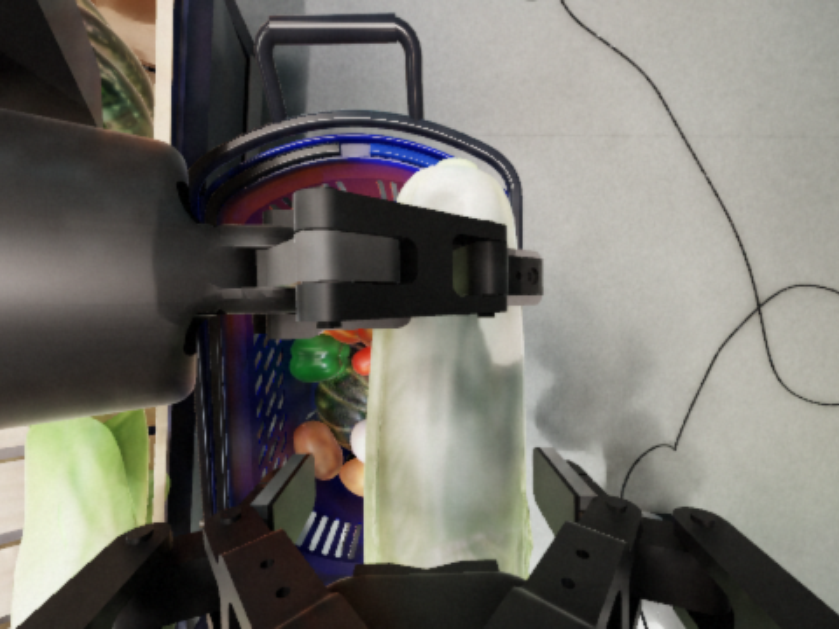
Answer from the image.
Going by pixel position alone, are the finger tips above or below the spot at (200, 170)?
below
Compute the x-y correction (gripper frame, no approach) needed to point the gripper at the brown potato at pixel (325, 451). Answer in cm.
left by 13.2, down by 13.8
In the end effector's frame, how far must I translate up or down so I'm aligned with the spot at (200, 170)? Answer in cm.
up by 19.2
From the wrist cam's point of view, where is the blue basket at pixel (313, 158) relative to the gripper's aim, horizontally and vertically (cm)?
left by 10.4, up by 20.5
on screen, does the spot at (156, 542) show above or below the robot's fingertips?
below
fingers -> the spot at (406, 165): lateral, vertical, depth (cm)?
left by 1.6, up by 19.8, forward by 19.8
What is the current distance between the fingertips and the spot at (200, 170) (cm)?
34.6
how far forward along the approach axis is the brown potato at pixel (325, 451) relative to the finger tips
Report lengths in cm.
33.4
